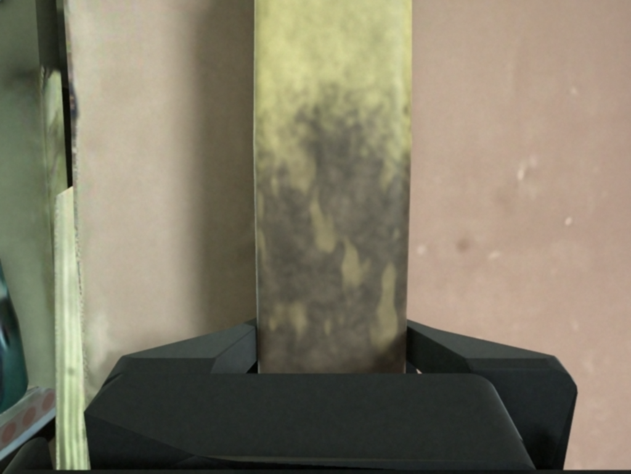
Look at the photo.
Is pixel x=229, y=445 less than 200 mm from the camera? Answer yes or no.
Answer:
yes
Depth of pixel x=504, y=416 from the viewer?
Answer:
Estimated at 85 mm.
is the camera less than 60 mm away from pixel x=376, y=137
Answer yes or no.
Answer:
no
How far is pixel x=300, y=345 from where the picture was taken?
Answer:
I'd say 141 mm.
